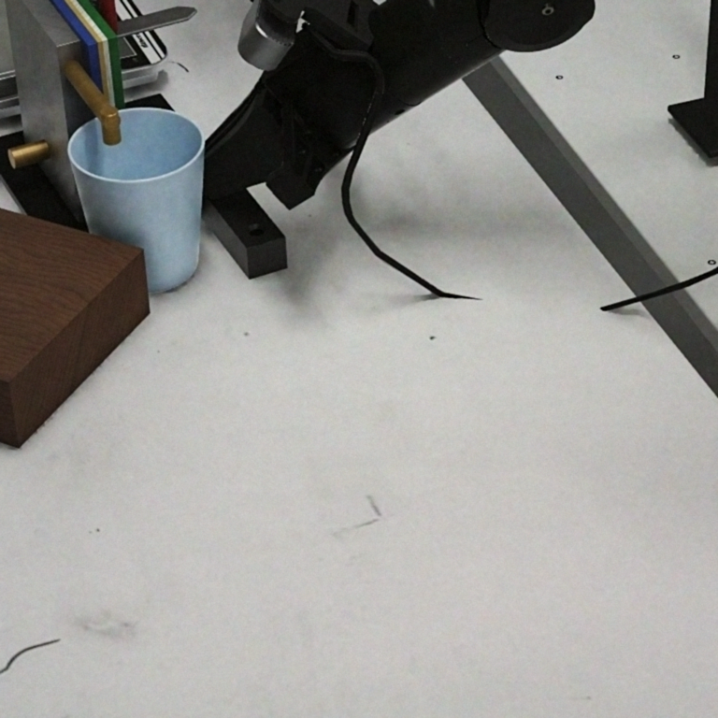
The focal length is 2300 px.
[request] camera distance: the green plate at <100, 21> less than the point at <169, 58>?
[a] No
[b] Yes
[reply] b
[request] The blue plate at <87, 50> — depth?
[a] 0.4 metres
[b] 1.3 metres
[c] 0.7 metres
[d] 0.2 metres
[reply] b
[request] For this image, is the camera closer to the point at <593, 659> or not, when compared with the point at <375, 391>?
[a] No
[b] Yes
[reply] b
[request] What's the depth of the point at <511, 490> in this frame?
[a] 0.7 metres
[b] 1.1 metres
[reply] b
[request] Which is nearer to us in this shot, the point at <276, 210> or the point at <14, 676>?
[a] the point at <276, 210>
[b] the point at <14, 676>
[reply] b
